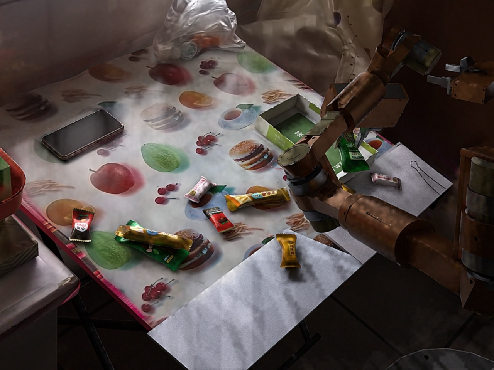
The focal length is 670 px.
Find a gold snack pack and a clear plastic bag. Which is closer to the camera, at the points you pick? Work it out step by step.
Gold snack pack: pixel (142, 235), depth: about 124.3 cm
Clear plastic bag: pixel (199, 33), depth: about 168.4 cm
Depths: 124.3 < 168.4
Closer to the camera: gold snack pack
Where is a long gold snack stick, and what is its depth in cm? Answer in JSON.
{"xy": [260, 198], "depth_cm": 139.4}
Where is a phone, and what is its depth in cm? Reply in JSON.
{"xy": [96, 133], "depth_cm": 144.4}
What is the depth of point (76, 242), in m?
1.244
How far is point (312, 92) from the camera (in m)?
1.723
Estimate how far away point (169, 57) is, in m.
1.682
